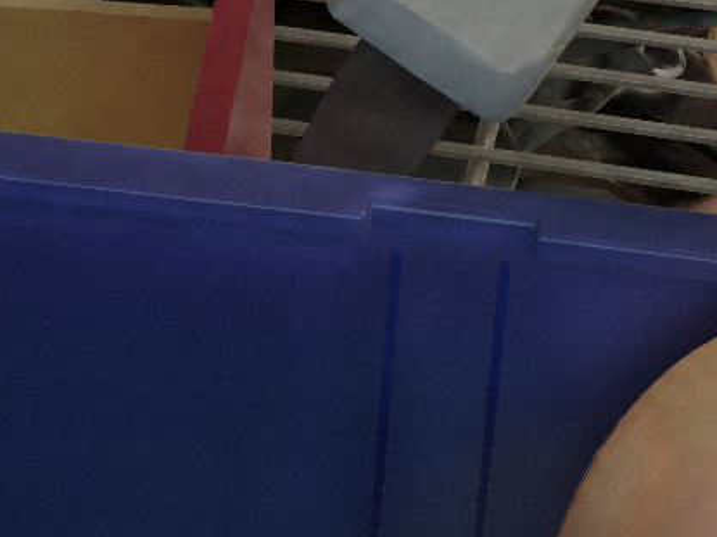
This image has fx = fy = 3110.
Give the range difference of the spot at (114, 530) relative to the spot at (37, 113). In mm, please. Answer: -141
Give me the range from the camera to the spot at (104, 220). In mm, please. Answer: 458
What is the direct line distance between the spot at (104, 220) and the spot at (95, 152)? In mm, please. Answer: 10
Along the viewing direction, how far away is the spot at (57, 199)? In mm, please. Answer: 453
